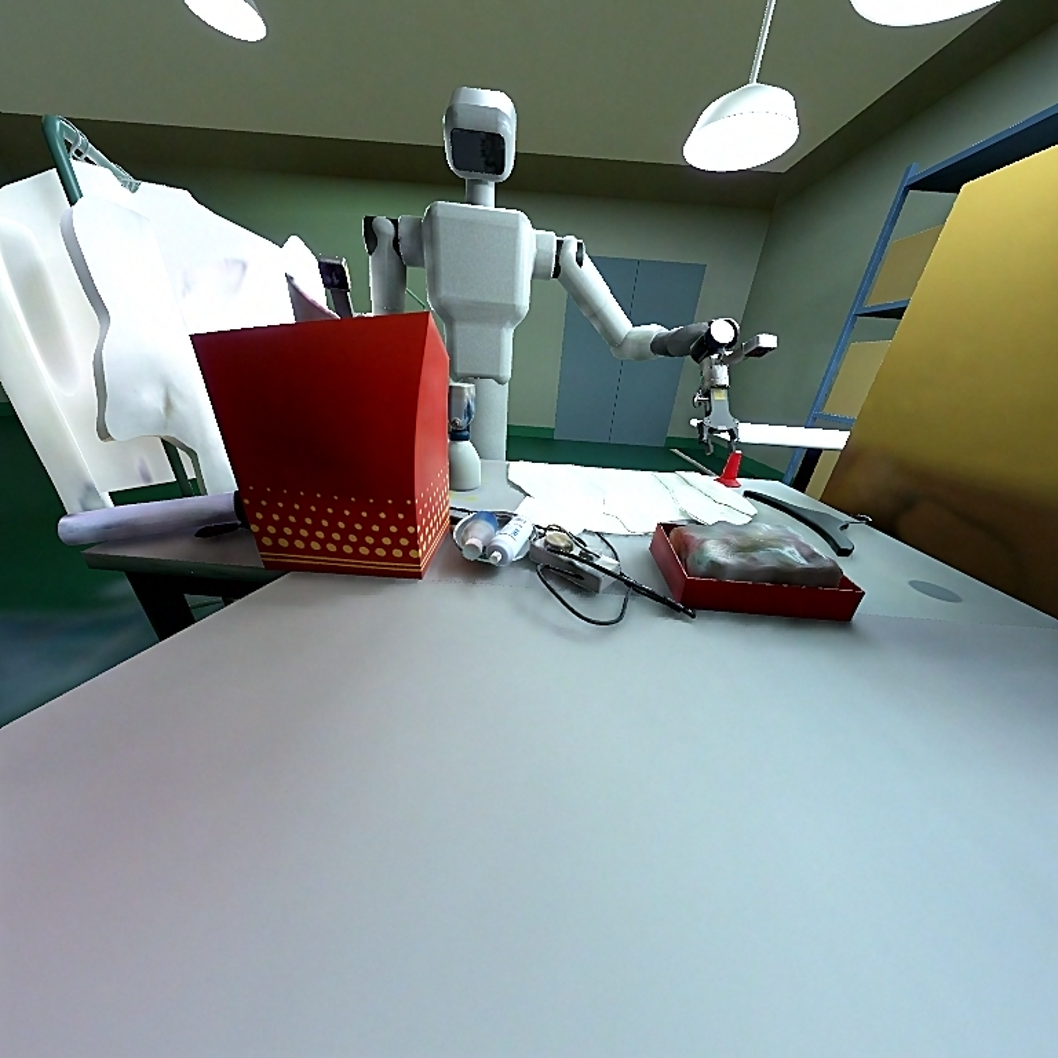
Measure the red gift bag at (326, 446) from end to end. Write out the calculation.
Actual size: about 27.9 cm
Edge pixels: (316, 321), (337, 574)
Size in the image = sqrt((337 - 316)^2 + (574 - 321)^2) = 254 px
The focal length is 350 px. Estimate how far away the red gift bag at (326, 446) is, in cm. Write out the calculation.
Distance from the camera = focal length * actual size / size in the image = 350 * 27.9 / 254 = 38.4 cm
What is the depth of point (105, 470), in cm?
85.7
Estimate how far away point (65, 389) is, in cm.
77.5
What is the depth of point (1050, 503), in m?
0.488
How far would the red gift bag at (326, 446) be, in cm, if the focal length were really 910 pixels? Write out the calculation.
Distance from the camera = focal length * actual size / size in the image = 910 * 27.9 / 254 = 100.0 cm
